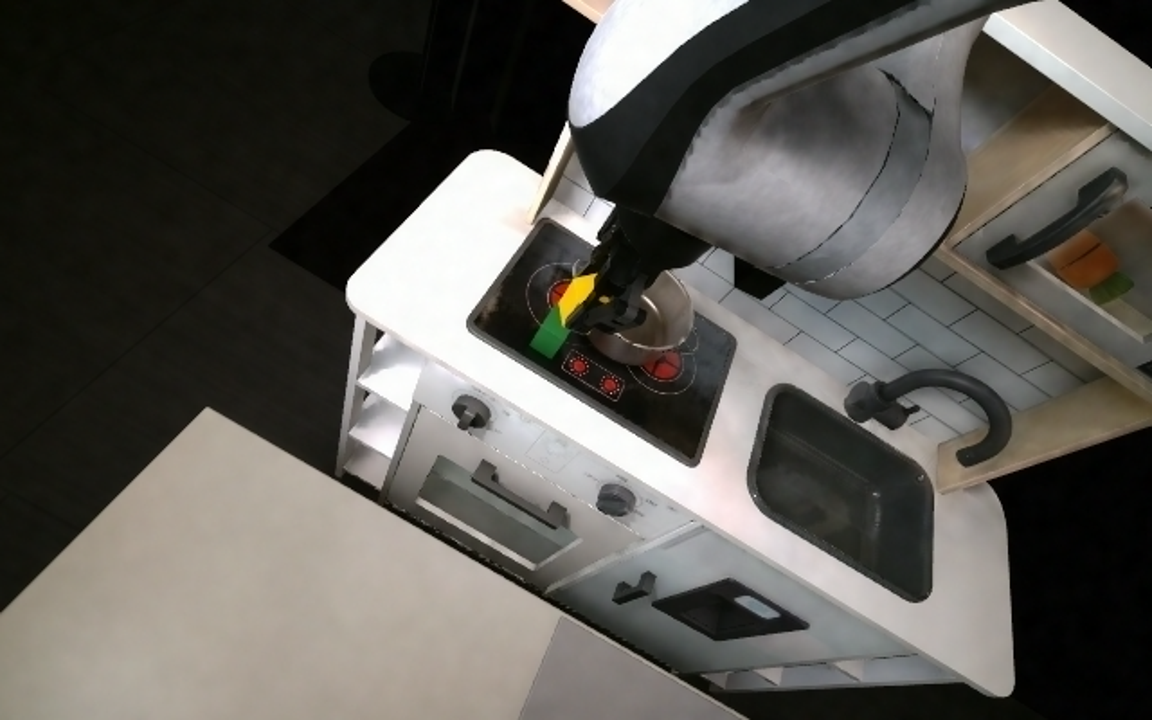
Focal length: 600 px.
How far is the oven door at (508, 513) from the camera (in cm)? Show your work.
Physical size ≈ 29.6 cm
Edge pixels: (403, 451), (591, 563)
Apparent size = √((591 - 403)² + (563 - 451)²) = 219 px
Distance = focal length × physical size / apparent size = 600 × 29.6 / 219 = 81.1 cm
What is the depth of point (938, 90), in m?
0.247
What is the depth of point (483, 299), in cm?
60.7
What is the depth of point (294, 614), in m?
0.527
